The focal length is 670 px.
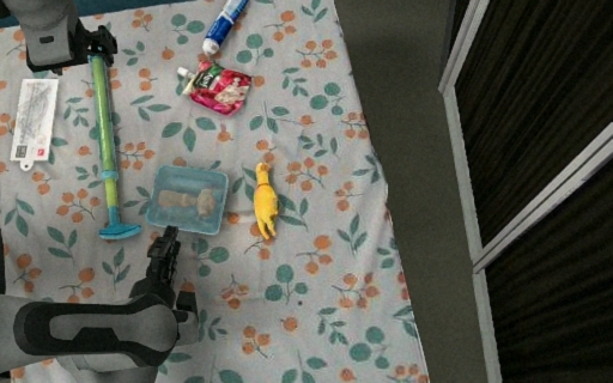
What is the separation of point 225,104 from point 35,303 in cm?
63.9

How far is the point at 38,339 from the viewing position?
0.753m

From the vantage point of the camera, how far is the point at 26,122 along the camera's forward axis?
131.8 centimetres

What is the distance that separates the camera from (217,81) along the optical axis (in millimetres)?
1319

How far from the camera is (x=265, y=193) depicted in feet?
4.040

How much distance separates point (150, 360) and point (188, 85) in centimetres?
62.2

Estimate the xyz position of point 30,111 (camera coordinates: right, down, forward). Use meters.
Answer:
(-0.550, -0.159, 1.325)

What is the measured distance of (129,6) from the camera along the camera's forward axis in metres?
1.404

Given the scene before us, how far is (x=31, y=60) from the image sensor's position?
1.032 m

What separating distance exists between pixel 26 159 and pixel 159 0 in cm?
42.9

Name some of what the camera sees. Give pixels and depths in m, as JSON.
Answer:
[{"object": "yellow rubber chicken", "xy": [266, 193], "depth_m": 1.232}, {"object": "red pouch", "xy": [220, 81], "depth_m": 1.319}, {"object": "blue green toy", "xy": [97, 90], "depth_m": 1.310}, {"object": "white package", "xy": [26, 145], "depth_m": 1.303}]

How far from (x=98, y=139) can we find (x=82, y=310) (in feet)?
1.795

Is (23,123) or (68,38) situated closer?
(68,38)

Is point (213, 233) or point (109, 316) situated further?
point (213, 233)

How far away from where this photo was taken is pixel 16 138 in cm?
130.9

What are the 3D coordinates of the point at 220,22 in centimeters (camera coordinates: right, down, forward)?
(-17.4, -34.5, 135.6)

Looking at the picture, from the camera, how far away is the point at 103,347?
32.43 inches

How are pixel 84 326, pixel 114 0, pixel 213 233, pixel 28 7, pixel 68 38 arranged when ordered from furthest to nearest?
pixel 114 0 → pixel 213 233 → pixel 68 38 → pixel 28 7 → pixel 84 326
